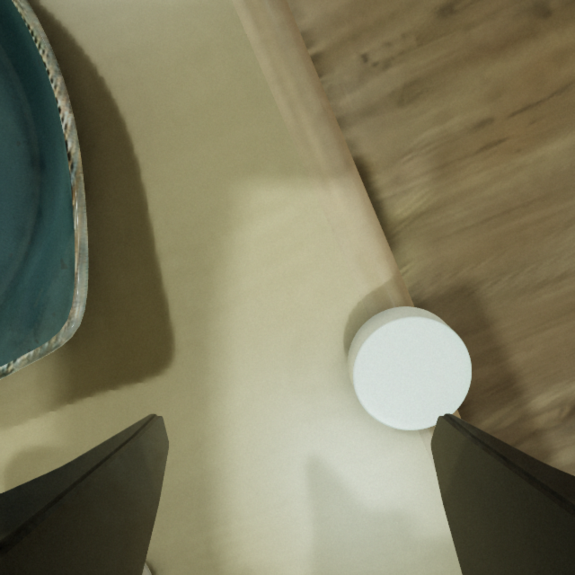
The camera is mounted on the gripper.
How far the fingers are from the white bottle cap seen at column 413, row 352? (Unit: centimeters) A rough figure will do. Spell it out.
Nine centimetres
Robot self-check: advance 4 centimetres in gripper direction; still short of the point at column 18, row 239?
Yes
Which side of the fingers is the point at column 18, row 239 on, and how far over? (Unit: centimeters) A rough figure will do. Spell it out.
Ten centimetres left
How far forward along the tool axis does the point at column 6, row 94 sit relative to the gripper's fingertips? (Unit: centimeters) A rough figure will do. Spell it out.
Twelve centimetres
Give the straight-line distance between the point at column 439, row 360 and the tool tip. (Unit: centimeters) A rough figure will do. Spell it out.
Ten centimetres
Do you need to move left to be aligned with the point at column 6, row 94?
Yes
